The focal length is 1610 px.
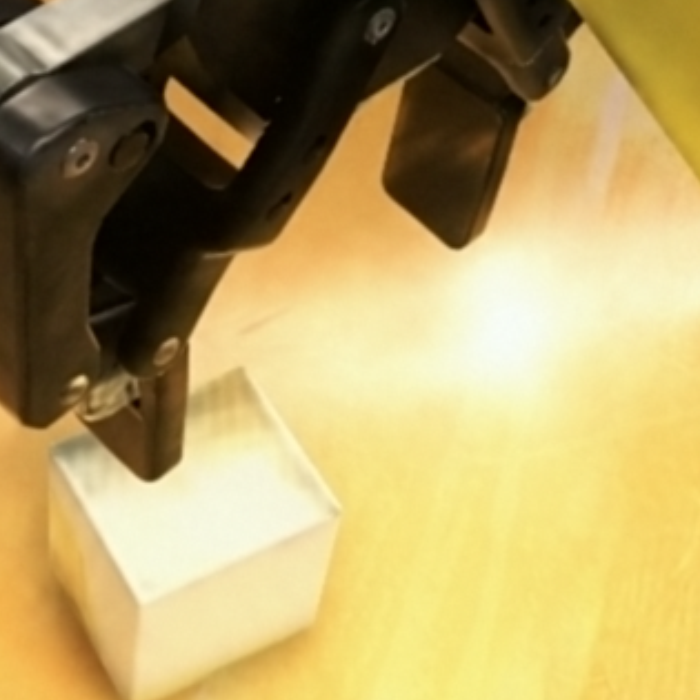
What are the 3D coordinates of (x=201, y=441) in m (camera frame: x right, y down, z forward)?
(-0.030, 0.018, 0.321)

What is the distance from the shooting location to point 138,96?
184mm

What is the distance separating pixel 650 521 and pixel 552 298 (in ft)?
0.22

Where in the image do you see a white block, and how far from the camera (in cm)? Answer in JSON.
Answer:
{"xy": [230, 567], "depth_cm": 30.7}

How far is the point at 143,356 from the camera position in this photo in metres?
0.23

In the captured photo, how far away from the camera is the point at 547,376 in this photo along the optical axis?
40.6 centimetres

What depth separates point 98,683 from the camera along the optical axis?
1.116 feet

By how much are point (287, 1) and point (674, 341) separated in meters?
0.24

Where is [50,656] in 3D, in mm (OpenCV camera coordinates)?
(-64, 65, 342)

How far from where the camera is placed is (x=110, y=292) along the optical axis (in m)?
0.23

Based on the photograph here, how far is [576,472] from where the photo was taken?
0.39 m

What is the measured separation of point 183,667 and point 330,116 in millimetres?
157

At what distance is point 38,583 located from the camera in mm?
352

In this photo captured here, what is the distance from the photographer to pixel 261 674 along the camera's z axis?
347 millimetres
